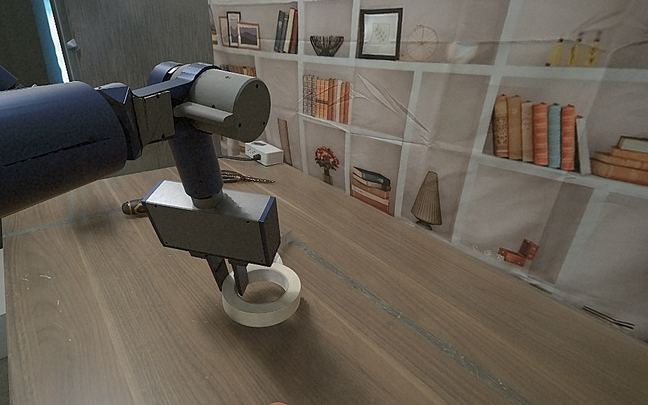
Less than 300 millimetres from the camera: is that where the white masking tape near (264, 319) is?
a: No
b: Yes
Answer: a
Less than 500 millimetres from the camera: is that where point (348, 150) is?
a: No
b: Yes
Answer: a
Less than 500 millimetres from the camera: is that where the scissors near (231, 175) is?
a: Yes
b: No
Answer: b
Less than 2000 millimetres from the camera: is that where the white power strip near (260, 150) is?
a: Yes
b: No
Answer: a
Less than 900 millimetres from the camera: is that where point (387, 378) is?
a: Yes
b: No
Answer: a
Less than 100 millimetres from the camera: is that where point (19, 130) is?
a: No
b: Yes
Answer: a
